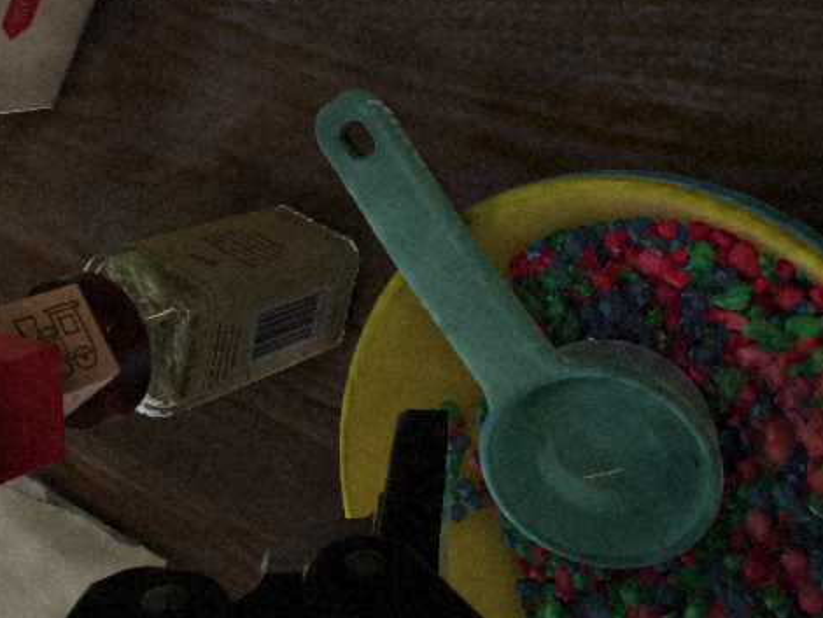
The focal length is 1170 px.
### Quick one: lateral offset from the jaws to the glass spice jar at pixel x=265, y=316? Give it in inches. A rough figure will do.
left 4 in

### Is the spot at pixel x=25, y=142 positioned to the left or right of the gripper in this frame?
left

### Is the scoop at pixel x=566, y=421 beyond where the jaws end up after a 9 in advance along their pointing direction? Answer yes or no.
no

### If the end effector travels 10 in straight along where it's pointed, does it stop short of the glass spice jar at pixel x=265, y=316? Answer yes or no.
no

### How much reach is still needed along the approach axis to get level with the spot at pixel x=25, y=142? Give it in inches. A rough figure will do.
about 13 in

